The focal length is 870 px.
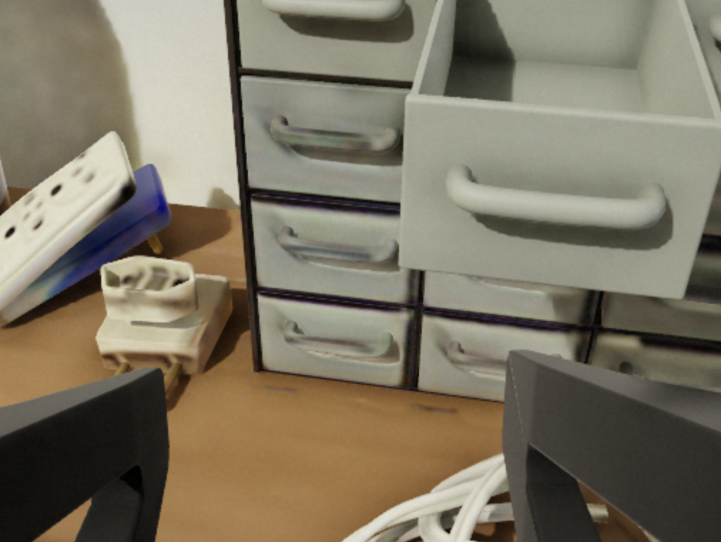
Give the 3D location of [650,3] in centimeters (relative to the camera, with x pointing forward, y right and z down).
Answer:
(21.9, 7.3, -6.8)

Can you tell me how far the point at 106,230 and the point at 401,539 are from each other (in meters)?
0.17

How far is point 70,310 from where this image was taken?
332 mm

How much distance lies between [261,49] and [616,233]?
118mm

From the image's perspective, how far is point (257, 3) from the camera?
0.729ft

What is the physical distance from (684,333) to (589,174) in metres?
0.14

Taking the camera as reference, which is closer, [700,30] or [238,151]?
[700,30]

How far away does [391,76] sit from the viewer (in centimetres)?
22.8

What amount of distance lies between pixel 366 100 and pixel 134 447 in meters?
0.15

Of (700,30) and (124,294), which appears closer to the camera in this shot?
(700,30)

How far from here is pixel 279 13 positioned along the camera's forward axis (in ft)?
0.70

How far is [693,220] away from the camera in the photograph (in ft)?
0.48

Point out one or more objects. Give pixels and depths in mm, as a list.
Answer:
- white multi-socket outlet [100,184]: 319 mm
- white plug adapter [140,330]: 300 mm
- coiled white cable [470,497]: 235 mm

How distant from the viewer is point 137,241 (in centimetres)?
33.9

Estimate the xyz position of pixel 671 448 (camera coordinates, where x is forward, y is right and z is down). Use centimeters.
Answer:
(6.1, 2.2, 1.2)

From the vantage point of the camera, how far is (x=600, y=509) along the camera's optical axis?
0.840 feet

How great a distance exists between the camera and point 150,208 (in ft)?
1.12

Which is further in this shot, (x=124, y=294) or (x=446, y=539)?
(x=124, y=294)
